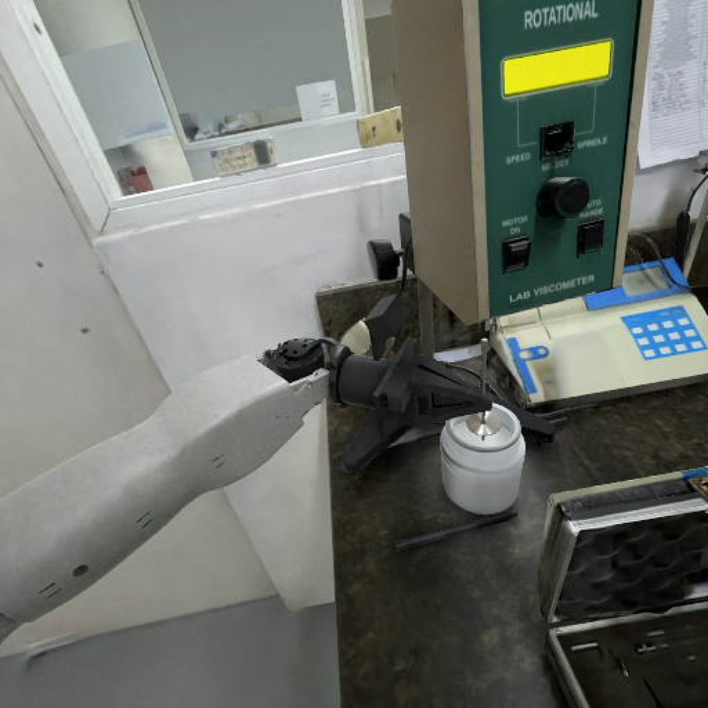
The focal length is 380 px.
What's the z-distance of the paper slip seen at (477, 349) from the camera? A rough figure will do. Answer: About 69cm.
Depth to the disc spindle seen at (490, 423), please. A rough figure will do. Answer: The disc spindle seen at (490, 423) sits about 38cm away.
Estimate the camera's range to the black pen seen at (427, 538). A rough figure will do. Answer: Maybe 41cm.
